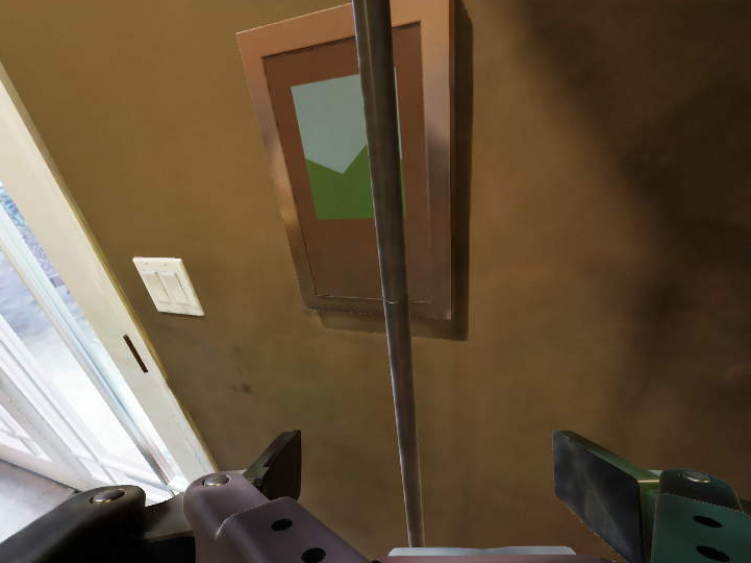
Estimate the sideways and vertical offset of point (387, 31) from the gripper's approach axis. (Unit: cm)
1.1 centimeters to the left, then 18.2 centimeters up
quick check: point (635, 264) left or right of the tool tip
Right
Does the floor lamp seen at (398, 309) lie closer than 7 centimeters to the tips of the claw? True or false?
False
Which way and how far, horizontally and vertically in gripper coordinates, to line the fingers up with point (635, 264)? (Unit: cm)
25.1 centimeters to the right, then 10.9 centimeters up
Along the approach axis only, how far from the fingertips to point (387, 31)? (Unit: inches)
0.6 inches
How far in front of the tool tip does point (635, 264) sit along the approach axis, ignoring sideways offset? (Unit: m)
0.212 meters
